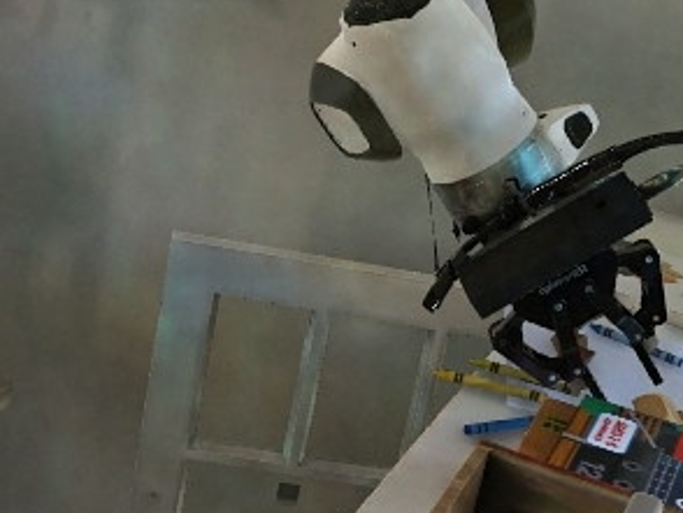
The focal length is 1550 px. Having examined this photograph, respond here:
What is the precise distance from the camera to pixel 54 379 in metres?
2.12

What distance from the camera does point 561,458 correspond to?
0.97 metres

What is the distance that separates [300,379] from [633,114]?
0.48m

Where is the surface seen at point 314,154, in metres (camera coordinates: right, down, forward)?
(-0.033, -0.125, 1.899)

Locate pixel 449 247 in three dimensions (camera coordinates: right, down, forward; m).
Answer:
(0.131, -0.011, 1.868)

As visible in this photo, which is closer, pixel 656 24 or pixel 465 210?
pixel 465 210

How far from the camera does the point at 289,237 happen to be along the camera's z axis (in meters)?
1.94

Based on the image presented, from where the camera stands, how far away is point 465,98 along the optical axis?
3.333ft

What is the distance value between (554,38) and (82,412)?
837 mm

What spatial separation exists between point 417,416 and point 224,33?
527 millimetres

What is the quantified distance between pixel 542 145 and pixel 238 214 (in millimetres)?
947

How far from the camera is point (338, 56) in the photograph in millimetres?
1083

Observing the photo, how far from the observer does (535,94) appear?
178.1cm

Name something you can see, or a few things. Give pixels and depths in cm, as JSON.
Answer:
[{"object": "yellow crayon", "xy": [491, 386], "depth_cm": 119.3}]

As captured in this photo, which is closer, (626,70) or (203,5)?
(626,70)

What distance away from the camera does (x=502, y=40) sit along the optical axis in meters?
1.12

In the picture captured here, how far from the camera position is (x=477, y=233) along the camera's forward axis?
103.6 centimetres

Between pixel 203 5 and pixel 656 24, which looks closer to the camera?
pixel 656 24
